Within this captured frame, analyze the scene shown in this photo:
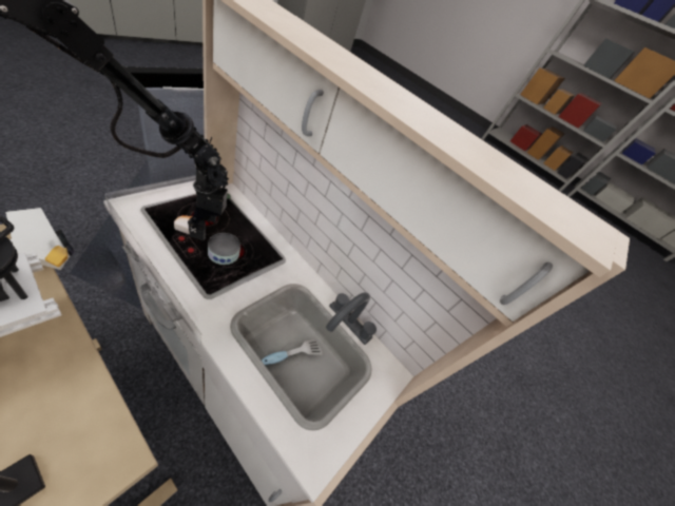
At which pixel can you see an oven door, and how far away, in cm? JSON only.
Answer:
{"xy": [187, 355], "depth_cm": 72.0}

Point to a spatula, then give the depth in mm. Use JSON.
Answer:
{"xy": [274, 357], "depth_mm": 577}

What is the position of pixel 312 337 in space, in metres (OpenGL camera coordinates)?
(-0.054, -0.184, -0.641)

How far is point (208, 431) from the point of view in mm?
863

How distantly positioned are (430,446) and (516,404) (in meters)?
0.49

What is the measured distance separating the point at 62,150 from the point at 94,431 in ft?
5.08

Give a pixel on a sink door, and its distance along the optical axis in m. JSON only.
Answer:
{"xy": [213, 404], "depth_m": 0.737}

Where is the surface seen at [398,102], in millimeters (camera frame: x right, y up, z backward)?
(71, 176, -345)

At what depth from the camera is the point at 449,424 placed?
3.624ft

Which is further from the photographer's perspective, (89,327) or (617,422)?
(617,422)

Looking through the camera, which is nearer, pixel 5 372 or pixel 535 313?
pixel 535 313

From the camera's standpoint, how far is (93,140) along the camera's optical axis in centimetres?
148.1

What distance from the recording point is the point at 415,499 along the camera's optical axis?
915mm

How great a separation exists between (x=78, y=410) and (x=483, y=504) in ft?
3.85

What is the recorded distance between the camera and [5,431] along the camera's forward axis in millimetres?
372

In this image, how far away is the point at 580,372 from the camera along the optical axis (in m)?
1.49

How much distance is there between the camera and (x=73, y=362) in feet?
1.44

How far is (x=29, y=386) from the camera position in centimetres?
40.7

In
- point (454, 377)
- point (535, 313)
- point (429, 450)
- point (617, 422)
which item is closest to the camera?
point (535, 313)

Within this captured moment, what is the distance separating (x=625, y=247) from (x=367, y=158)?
28.4 centimetres
